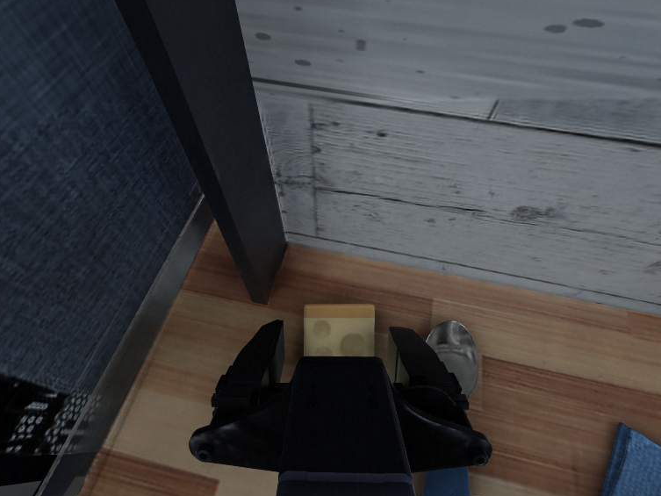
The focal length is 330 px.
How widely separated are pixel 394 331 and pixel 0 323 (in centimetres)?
17.0

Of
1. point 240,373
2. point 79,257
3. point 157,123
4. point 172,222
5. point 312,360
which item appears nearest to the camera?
point 312,360

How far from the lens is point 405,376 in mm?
131

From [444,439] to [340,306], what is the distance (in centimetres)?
7.7

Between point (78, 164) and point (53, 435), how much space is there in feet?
0.467

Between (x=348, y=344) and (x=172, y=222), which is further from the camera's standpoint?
(x=172, y=222)

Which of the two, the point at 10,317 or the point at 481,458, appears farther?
the point at 10,317

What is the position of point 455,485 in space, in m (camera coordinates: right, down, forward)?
(0.056, 0.105, 0.148)

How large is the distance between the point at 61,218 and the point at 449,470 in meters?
0.214

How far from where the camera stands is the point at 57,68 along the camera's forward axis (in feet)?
0.463

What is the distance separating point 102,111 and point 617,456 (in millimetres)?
308

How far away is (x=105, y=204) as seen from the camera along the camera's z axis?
180mm

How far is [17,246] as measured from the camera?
0.457 feet

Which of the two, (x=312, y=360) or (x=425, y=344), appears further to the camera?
(x=425, y=344)

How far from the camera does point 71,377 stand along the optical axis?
0.591 feet

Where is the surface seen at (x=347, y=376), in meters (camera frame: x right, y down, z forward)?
(0.005, 0.037, 0.096)

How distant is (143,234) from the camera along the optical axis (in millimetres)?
215

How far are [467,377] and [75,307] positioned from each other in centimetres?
21.2

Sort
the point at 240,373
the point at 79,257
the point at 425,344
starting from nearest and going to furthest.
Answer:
1. the point at 240,373
2. the point at 425,344
3. the point at 79,257

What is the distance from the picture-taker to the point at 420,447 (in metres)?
0.111

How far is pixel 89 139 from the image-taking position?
162 mm

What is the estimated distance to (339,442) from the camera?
7.5cm

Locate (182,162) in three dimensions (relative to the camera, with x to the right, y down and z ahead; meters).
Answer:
(-0.107, -0.061, 0.241)
